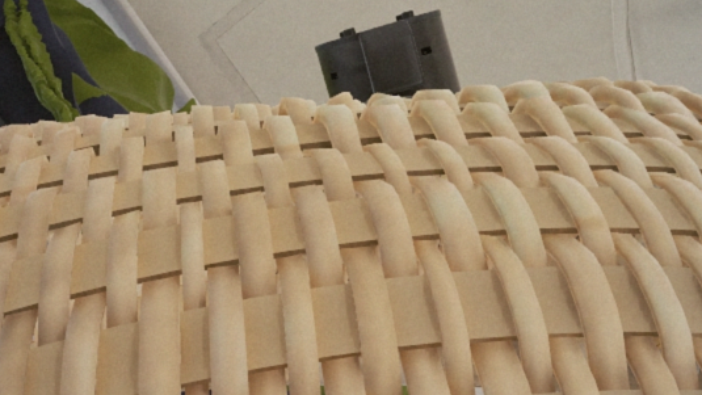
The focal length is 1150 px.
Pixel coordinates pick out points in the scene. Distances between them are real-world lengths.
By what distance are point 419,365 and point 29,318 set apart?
37 millimetres

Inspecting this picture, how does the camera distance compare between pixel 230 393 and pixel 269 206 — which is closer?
pixel 230 393

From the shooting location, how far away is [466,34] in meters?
1.110

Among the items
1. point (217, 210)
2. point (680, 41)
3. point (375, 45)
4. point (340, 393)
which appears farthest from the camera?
point (680, 41)

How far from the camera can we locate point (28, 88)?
64.6 centimetres

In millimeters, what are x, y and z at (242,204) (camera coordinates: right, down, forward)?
(-11, 1, 117)

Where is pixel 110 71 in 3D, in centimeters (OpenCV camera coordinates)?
(-15.5, -8.1, 73.7)

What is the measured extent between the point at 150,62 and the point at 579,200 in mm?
671

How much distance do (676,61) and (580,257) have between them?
1.016 meters

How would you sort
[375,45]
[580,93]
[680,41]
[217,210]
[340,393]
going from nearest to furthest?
1. [340,393]
2. [217,210]
3. [580,93]
4. [375,45]
5. [680,41]

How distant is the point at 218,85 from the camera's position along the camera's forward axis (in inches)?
45.31

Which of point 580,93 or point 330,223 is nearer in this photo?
point 330,223

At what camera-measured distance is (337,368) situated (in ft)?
0.319

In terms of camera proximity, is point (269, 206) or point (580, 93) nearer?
point (269, 206)

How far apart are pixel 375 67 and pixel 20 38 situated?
259 millimetres

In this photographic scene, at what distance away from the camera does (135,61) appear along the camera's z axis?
0.758m

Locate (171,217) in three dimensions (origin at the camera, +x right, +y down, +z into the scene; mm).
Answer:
(-18, 2, 117)

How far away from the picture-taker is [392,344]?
98 mm

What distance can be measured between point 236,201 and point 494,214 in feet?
0.087

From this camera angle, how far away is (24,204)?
0.127 meters

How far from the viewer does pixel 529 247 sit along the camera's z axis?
4.31 inches

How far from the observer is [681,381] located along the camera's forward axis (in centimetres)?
10.0
